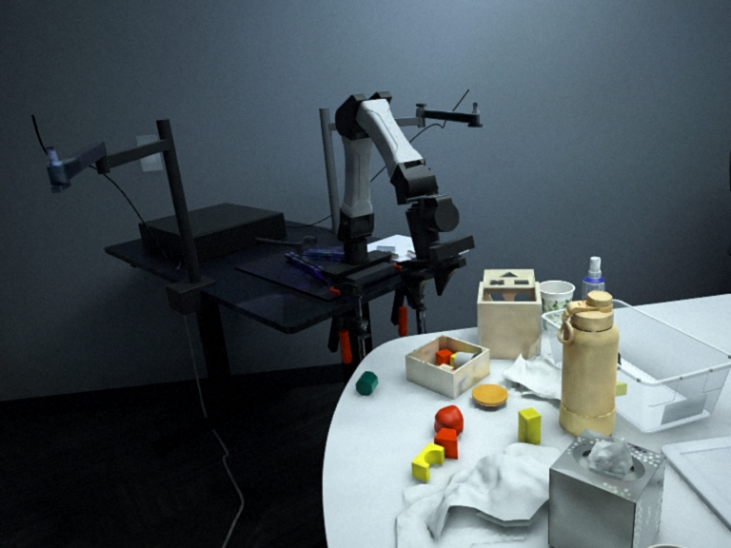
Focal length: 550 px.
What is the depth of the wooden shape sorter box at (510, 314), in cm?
119.5
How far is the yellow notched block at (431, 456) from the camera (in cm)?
93.5
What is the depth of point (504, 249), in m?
2.46
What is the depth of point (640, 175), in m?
2.39
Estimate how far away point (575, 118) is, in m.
2.29
